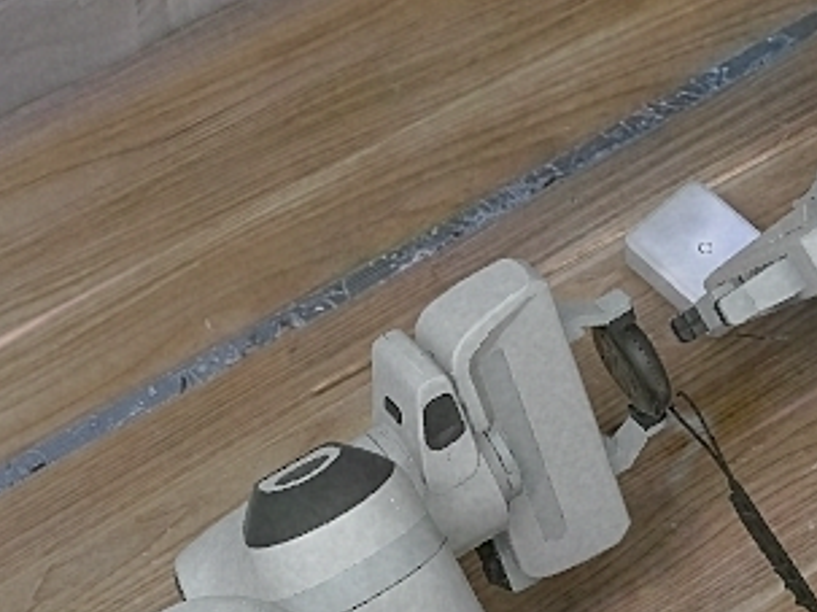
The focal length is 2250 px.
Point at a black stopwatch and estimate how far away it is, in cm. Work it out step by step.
Position in the image: (634, 354)
Edge pixels: (616, 331), (659, 417)
Size in the image = sqrt((659 - 616)^2 + (417 - 331)^2) = 96 px
Physical size ≈ 5.7 cm
Depth = focal length * physical size / size in the image = 2250 * 5.7 / 96 = 133.6 cm
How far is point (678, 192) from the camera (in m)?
1.64
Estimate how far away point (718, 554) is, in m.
1.51
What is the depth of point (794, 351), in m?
1.60
